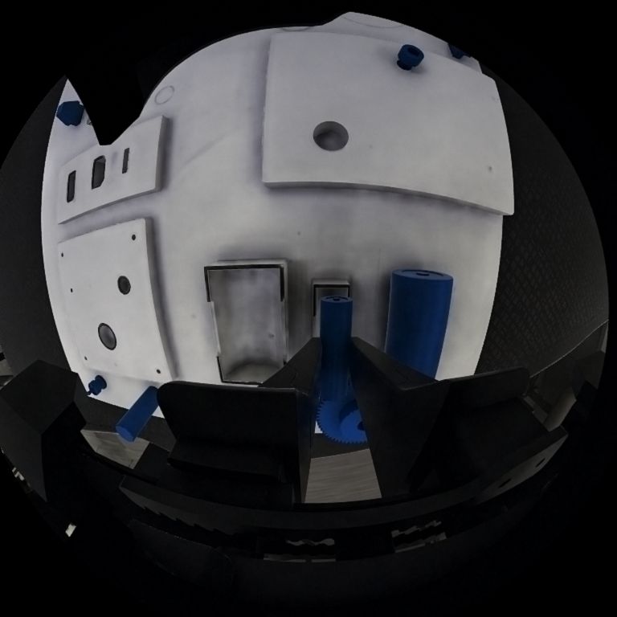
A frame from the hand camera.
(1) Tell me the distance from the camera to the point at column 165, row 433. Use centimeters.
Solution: 17.5cm
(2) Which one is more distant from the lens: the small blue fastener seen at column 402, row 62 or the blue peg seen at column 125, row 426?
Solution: the blue peg
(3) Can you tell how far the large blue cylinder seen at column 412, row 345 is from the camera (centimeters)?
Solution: 10.4cm
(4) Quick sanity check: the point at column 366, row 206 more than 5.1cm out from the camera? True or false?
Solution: true
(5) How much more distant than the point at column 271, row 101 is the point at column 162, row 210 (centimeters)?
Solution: 2.8cm
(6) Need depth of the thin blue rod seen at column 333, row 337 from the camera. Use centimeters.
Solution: 9.9cm
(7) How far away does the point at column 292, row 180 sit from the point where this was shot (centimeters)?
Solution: 9.6cm
